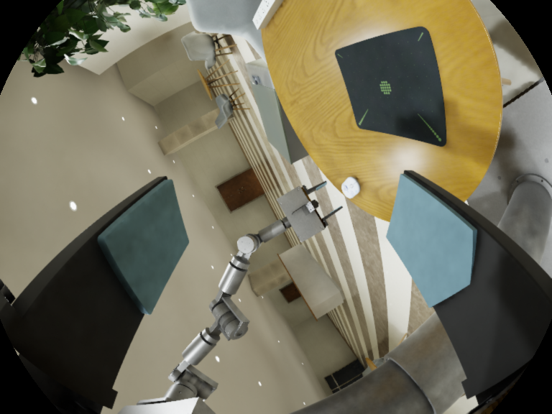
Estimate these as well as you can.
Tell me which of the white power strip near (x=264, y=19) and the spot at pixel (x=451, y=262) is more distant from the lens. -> the white power strip near (x=264, y=19)
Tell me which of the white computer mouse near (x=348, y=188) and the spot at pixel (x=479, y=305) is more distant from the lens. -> the white computer mouse near (x=348, y=188)
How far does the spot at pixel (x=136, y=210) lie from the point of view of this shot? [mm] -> roughly 47 mm
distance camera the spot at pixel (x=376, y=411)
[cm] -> roughly 14.3 cm
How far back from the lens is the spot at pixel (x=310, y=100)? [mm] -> roughly 604 mm
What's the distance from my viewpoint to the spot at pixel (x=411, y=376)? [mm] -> roughly 157 mm
